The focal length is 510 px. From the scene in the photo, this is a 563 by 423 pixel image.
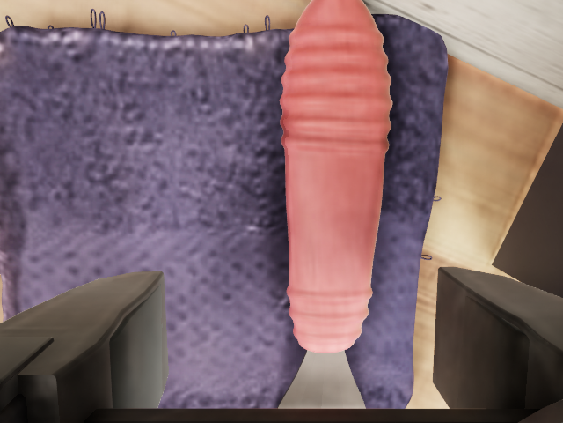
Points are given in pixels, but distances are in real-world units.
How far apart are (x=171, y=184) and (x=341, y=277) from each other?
0.04m

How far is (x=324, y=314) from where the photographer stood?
0.364 feet

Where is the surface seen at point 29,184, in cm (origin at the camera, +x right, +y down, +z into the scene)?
(-5.6, -0.6, 11.4)

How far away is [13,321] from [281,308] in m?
0.07

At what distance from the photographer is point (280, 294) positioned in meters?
0.12

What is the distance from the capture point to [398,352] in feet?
0.42

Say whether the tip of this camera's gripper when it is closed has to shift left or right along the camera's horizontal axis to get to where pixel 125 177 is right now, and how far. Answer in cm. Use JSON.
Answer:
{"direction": "left", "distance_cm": 3.9}

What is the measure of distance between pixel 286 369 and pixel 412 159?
0.06 meters

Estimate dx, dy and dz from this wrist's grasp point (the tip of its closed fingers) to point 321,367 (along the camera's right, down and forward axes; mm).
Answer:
(5, 14, 20)

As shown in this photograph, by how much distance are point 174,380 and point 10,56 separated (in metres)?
0.08

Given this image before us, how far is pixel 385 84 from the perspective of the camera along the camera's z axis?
105 millimetres

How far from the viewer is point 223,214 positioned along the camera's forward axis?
0.12 m

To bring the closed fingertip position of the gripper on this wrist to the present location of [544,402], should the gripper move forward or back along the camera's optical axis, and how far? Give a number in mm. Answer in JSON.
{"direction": "back", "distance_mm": 40}

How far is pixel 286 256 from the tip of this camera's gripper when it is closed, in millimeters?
23

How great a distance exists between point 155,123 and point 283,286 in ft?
0.16

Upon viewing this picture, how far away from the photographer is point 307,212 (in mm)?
106

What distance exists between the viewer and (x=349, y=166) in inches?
4.09

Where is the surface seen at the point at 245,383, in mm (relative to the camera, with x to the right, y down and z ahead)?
(-9, 42, 125)

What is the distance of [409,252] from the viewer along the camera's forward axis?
123mm

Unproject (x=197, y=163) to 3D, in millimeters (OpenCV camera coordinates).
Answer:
(-19, -11, 115)

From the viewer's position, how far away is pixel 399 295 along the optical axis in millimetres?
125
